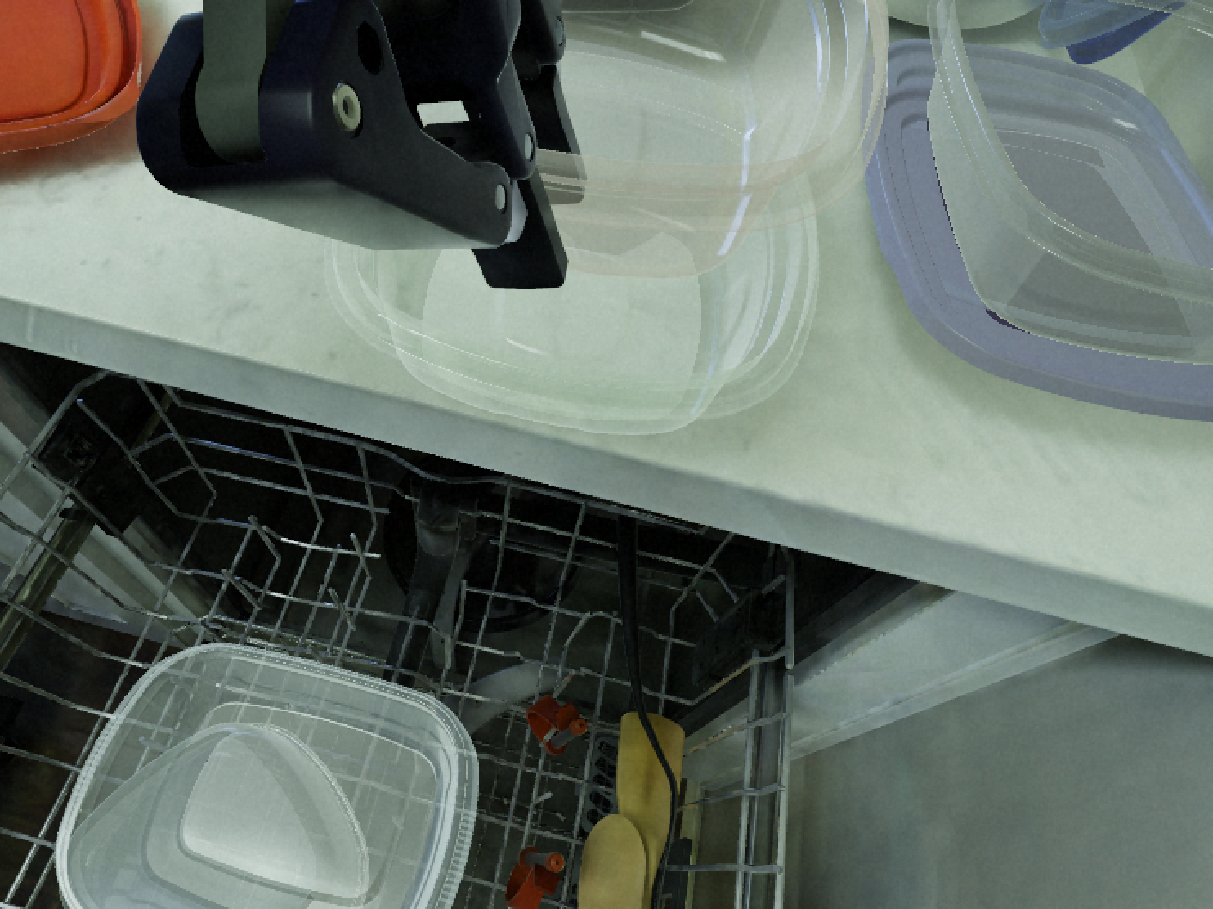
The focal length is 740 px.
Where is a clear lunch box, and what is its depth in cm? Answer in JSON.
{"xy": [389, 805], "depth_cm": 46.1}
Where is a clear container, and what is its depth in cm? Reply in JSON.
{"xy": [1136, 118], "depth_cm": 36.8}
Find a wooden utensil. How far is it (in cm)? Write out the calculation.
Location: (617, 846)
Edge pixels: (581, 861), (645, 861)
Size in pixels = 645 - 581 = 64 px
Real size: about 4.6 cm
Depth = focal length * real size / size in pixels = 740 * 4.6 / 64 = 53.2 cm
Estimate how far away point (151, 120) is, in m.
0.089
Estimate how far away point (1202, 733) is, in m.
0.311
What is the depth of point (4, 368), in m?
0.488
